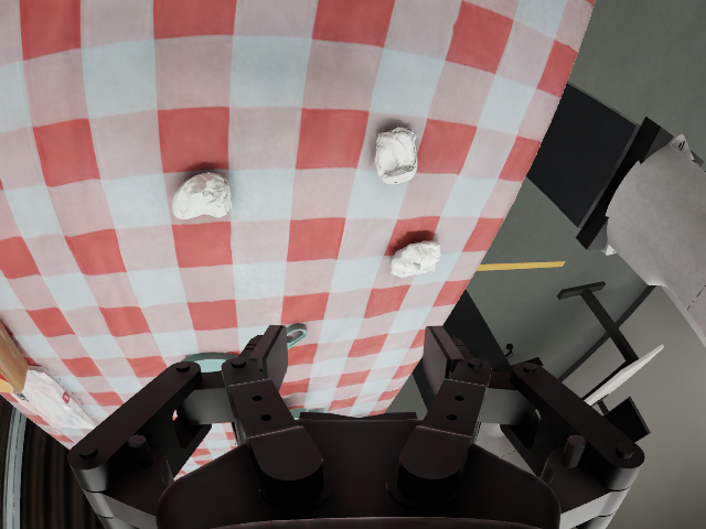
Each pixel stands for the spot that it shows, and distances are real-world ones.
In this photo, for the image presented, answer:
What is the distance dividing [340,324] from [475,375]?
248 millimetres

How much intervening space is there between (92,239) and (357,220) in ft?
0.631

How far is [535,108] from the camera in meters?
0.222

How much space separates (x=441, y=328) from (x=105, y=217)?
0.701 feet

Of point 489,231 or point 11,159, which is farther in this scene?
point 489,231

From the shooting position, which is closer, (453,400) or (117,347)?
(453,400)

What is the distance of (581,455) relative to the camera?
6.5 cm

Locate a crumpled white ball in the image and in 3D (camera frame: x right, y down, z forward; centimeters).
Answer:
(388, 155), at (2.1, -6.5, 20.2)

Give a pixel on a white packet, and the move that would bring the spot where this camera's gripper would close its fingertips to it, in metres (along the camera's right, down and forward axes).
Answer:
[36,392], offset (-0.368, 0.112, 0.118)

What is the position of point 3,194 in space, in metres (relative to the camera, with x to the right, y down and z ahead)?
(-0.230, -0.046, 0.147)

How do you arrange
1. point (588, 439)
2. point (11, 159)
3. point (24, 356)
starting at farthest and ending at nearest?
point (24, 356) → point (11, 159) → point (588, 439)

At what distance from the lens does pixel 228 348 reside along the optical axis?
1.072 ft

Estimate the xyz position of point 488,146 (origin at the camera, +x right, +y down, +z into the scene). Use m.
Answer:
(0.099, -0.087, 0.236)

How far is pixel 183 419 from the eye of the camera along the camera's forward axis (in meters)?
0.101

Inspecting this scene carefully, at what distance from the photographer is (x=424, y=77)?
7.43 inches

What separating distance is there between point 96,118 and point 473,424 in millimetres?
215

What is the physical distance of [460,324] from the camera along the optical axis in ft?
2.302

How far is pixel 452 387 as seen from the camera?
3.46 inches

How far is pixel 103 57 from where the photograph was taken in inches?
4.85
